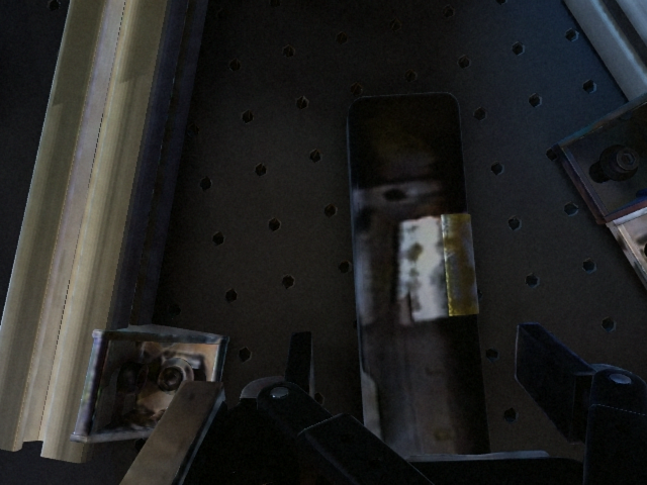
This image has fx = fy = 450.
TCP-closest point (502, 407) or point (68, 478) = Point (502, 407)
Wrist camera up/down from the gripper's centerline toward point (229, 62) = Up
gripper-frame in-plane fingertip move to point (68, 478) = 14 cm to the left and 7 cm down
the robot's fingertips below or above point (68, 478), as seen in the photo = Above
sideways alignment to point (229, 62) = 7 cm to the left
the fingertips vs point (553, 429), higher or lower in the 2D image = Higher
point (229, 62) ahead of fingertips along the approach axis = 6 cm
